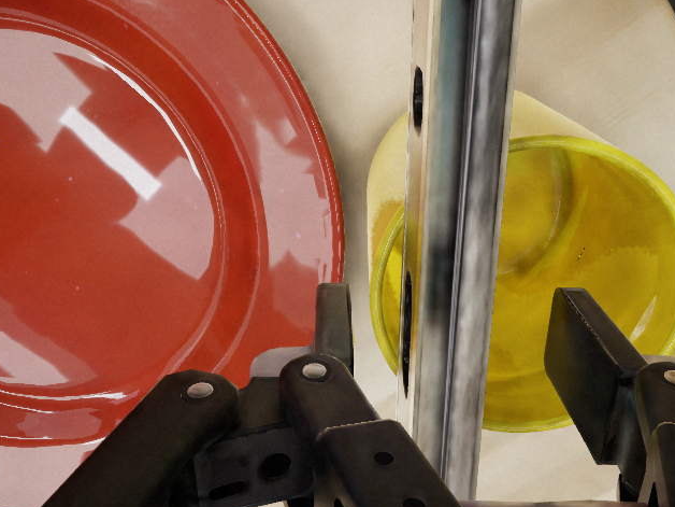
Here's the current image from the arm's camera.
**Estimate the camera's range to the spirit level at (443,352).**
15.1 cm

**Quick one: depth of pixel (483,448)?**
33.0 cm

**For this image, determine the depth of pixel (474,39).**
12.8 cm

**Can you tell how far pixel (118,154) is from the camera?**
27.5 cm

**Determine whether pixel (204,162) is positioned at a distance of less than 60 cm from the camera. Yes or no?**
Yes

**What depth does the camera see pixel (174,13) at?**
24.0 cm

